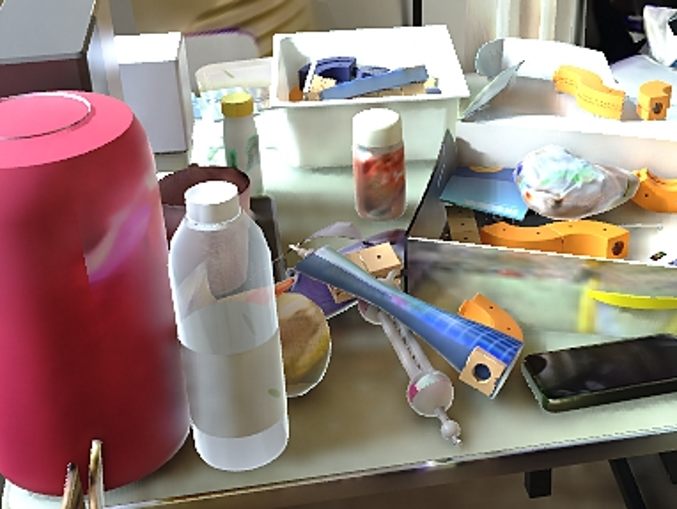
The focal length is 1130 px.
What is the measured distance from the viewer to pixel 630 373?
1.074 m

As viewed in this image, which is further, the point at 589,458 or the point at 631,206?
the point at 631,206

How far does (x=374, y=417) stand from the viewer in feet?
3.507

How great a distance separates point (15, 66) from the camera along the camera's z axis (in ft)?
3.354

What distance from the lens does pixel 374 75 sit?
62.95 inches

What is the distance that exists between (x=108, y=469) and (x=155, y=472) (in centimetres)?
5.1

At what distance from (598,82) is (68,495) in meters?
0.983

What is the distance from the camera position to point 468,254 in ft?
3.836

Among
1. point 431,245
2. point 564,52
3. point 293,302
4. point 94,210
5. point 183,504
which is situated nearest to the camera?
point 94,210

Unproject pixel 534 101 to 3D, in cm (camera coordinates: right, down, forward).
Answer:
(28.2, -22.0, 161.1)

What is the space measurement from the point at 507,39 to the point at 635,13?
40.98 inches

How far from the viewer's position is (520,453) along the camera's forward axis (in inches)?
39.78

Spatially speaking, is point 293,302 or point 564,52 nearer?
point 293,302

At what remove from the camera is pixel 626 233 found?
1.282 m

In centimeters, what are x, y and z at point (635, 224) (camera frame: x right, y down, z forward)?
(36.6, -3.7, 136.9)

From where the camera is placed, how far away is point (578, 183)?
52.21 inches

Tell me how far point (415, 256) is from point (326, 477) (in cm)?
28.4

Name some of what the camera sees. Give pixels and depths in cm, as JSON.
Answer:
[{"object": "tall clear bottle", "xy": [224, 344], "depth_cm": 94.3}, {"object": "blue tapered tube", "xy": [493, 348], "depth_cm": 104.8}, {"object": "jar", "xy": [373, 165], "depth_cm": 138.2}, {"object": "phone", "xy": [621, 369], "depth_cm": 108.0}]
